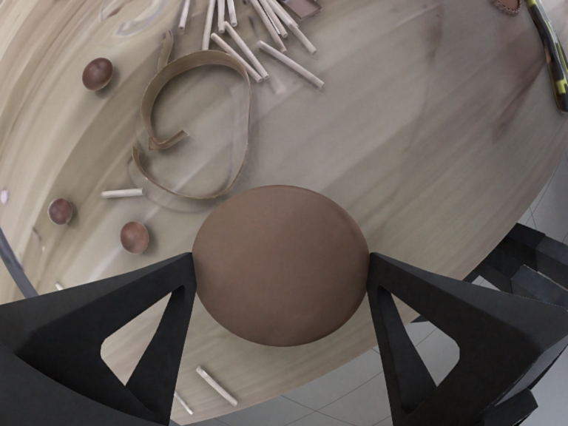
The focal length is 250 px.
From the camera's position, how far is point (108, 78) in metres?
0.127

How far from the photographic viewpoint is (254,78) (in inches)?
5.26

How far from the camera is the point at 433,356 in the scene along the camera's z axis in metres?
1.132

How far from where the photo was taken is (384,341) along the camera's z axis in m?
0.074

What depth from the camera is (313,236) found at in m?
0.092

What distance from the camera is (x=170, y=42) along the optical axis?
127mm

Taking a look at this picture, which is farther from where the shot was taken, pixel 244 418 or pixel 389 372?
pixel 244 418

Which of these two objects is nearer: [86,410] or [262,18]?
[86,410]

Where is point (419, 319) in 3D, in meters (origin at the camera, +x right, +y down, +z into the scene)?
(0.503, 0.394, 0.765)

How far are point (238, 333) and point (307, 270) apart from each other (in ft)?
0.148

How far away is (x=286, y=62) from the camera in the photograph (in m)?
0.131

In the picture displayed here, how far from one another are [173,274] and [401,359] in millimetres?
82

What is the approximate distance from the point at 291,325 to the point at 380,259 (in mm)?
49

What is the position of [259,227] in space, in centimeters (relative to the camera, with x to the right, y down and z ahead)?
(-0.9, 0.5, 9.1)

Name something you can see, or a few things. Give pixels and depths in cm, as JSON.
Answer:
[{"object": "reddish-brown ball", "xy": [63, 212], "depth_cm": 14.2}, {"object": "white stick", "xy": [123, 194], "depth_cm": 14.9}, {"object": "brown ball", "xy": [137, 232], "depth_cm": 14.6}, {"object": "plain brown disc", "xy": [285, 236], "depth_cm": 9.2}, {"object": "off-white stick", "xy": [260, 44], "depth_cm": 12.7}]

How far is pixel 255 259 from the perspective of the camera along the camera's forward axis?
9.4cm

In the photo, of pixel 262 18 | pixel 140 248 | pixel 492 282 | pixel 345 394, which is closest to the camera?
pixel 262 18

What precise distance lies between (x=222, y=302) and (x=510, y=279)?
21.91 inches
